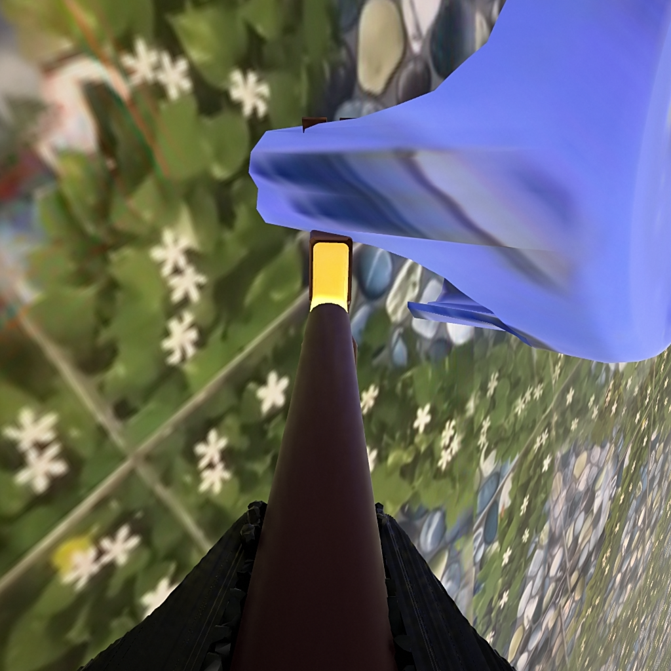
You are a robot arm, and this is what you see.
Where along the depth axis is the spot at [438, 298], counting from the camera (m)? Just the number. 0.44
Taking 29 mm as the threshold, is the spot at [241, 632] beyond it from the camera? yes
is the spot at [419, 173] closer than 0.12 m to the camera no
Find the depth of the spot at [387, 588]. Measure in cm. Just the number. 7
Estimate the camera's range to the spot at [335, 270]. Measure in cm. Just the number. 24
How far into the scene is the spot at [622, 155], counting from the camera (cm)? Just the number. 20
